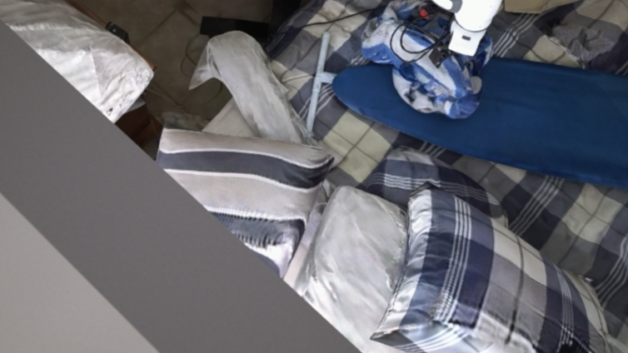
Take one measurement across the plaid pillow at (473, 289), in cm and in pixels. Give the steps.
True span ≈ 55.2 cm
Edges: (403, 262), (605, 339)
Span in the image = √((605 − 403)² + (339 − 262)²) = 216 px
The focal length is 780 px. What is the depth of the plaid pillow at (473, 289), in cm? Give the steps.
Distance from the camera = focal length × true span / span in the image = 780 × 55.2 / 216 = 199.3 cm
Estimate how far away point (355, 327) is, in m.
1.957
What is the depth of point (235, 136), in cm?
219.9
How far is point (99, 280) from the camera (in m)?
0.745
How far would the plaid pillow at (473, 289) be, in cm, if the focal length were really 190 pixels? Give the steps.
Distance from the camera = focal length × true span / span in the image = 190 × 55.2 / 216 = 48.6 cm
